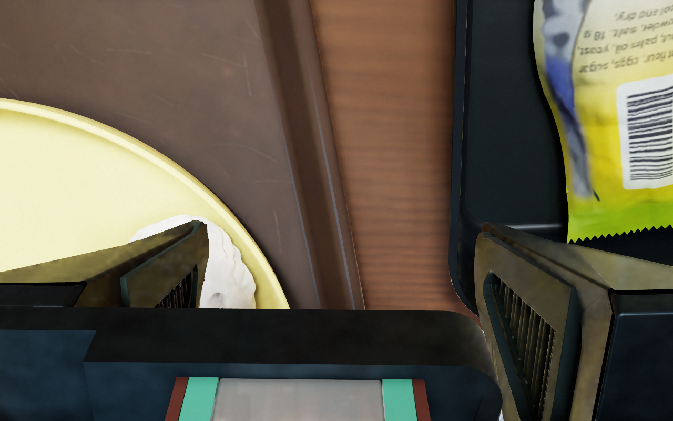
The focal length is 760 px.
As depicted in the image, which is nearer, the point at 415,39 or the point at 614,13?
the point at 614,13

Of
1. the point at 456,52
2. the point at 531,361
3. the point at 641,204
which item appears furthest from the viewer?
the point at 641,204

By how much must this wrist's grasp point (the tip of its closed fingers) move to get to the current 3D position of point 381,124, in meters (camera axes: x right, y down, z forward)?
(0.014, -0.036, 0.057)

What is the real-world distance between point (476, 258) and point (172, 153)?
0.11 m

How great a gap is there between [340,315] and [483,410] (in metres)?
0.02

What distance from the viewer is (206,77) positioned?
22.3cm

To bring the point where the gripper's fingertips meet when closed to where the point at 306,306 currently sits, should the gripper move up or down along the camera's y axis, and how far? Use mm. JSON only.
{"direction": "down", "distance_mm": 24}

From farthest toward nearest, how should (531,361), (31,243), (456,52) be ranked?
(31,243), (456,52), (531,361)

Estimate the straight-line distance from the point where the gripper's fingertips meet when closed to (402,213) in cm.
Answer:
7.6

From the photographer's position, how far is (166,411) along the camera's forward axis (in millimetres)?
93

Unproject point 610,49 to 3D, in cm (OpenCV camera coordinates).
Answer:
(7.0, -4.1, 19.7)

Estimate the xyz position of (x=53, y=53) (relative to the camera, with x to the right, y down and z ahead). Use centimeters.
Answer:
(-8.1, -4.5, 22.0)

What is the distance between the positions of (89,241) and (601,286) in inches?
7.21

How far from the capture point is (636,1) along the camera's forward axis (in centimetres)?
19.0

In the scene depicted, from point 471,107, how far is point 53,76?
12.3 cm

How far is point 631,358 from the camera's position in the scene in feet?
0.34

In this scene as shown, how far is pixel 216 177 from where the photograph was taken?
239 mm

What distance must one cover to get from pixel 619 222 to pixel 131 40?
15.3cm

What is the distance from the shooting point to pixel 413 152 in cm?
24.0

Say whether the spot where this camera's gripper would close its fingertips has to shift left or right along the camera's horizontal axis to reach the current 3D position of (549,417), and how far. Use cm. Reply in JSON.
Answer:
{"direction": "right", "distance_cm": 3.7}

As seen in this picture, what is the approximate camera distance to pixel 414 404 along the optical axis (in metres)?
0.09

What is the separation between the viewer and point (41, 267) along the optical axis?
11.6cm

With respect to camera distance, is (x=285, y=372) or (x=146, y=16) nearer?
(x=285, y=372)

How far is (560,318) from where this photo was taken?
0.405 feet

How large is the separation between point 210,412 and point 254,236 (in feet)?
0.54

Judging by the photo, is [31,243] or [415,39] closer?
[415,39]

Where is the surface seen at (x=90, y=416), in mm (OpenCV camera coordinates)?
(-33, 27, 101)
